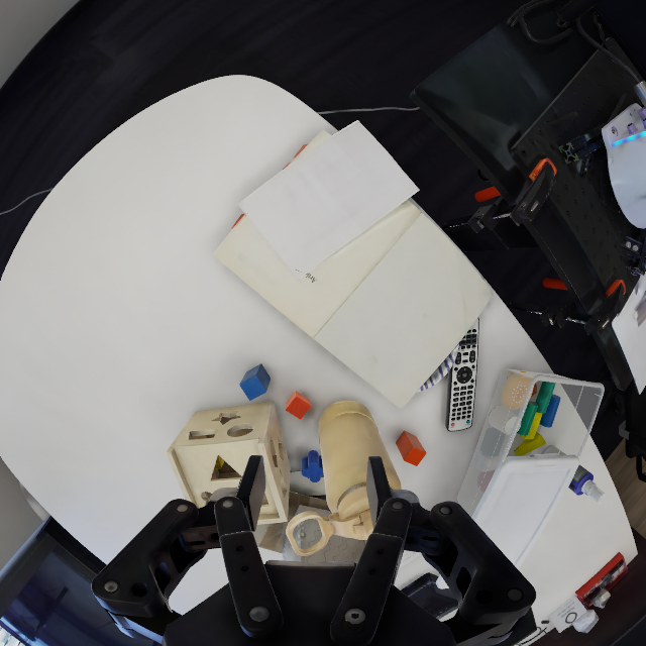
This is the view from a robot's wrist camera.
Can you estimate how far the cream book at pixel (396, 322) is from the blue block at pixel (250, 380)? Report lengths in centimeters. Approximately 22.3 centimeters.
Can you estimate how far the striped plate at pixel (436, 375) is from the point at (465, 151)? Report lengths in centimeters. Approximately 33.1 centimeters.
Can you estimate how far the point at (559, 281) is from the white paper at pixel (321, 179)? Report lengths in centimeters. Approximately 44.9 centimeters.
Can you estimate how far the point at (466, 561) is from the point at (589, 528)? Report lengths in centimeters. Approximately 113.7 centimeters.
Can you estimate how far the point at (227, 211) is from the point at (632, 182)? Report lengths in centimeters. Approximately 58.1 centimeters.
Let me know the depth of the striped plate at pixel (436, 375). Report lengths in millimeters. 500 millimeters from the camera.
